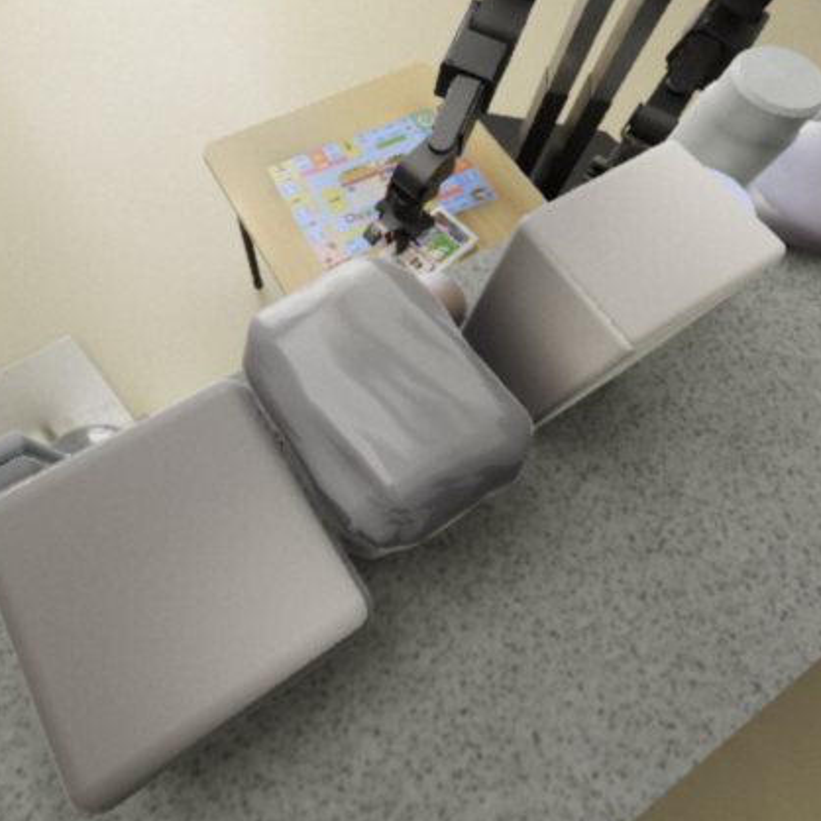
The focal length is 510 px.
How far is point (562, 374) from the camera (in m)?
0.361
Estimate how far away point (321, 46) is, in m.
1.976
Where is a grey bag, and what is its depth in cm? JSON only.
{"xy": [421, 460], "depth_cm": 31.4}
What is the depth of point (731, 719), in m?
0.405
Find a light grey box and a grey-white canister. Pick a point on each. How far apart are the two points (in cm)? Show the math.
Light grey box: at (128, 543), depth: about 31.8 cm
Grey-white canister: at (780, 99), depth: about 39.1 cm
Difference across the image: about 56.4 cm
Depth difference = 39.1 - 31.8 = 7.3 cm
Distance = sqrt(difference across the image^2 + depth difference^2) = sqrt(56.4^2 + 7.3^2) = 56.9 cm
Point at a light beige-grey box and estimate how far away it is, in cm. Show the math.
Location: (578, 256)
Opposite edges: (558, 198), (661, 343)
Span in the image = sqrt((661 - 558)^2 + (343 - 198)^2) = 178 px
Real span: about 11.0 cm
Depth = focal length * real span / span in the image = 510 * 11.0 / 178 = 31.5 cm
